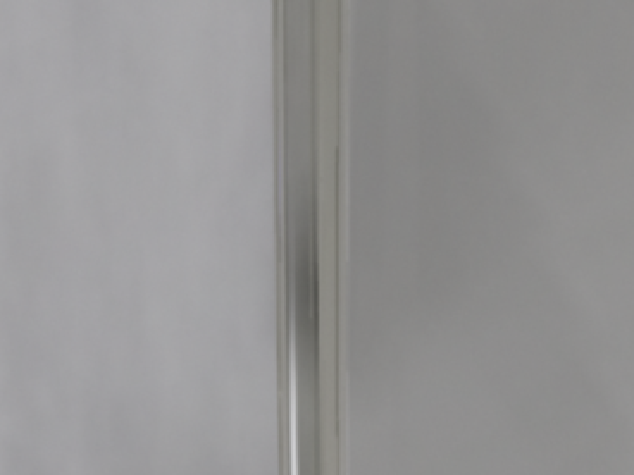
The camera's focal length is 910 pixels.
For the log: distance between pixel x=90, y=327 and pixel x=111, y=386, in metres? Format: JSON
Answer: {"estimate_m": 0.008}
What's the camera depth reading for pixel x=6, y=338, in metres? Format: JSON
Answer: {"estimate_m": 0.114}
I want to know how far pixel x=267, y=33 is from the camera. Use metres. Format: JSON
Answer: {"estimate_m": 0.113}
